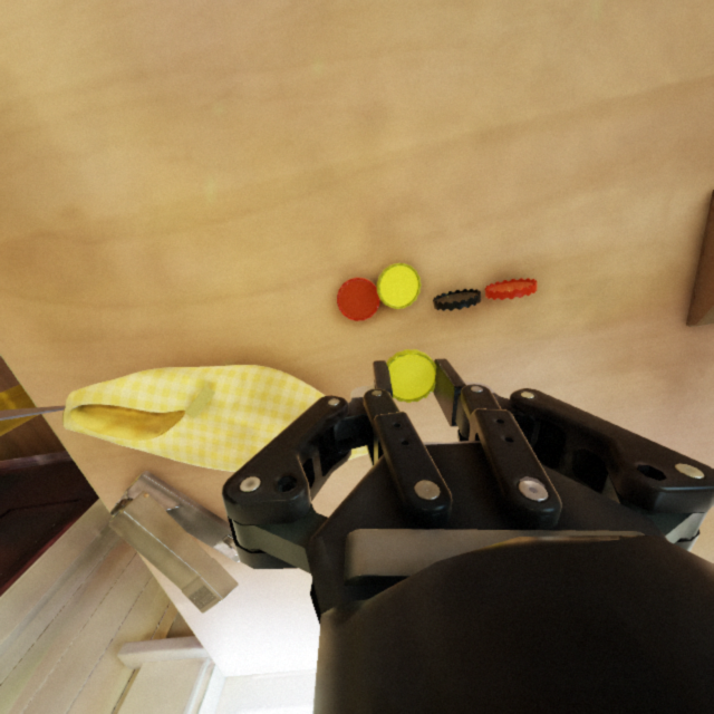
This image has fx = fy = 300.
How far does the gray stapler near (170, 512) lie from the point of view of this shot? Tell me briefly. It's about 29.8 cm away.
How far off is the yellow disc near (420, 378) from whoever took this picture? Tell me briefly. Depth: 16.9 cm.
Using depth, how far is the black disc near (466, 295) from the yellow disc near (420, 378)? Tell me briefly. approx 7.7 cm
Which is closer to the camera if you compare the red disc near (362, 290) and the spot at pixel (315, 420)? Tell me briefly. It looks like the spot at pixel (315, 420) is nearer.
So how far away from us is the black disc near (466, 295) in this picture? Tell me briefly. Somewhere near 20.5 cm.
Checking: how far is the spot at pixel (438, 667) from my camera right now? Tell me briefly. 3.2 cm, roughly.
is the spot at pixel (240, 49) closer than 9 cm to the camera
Yes or no? No
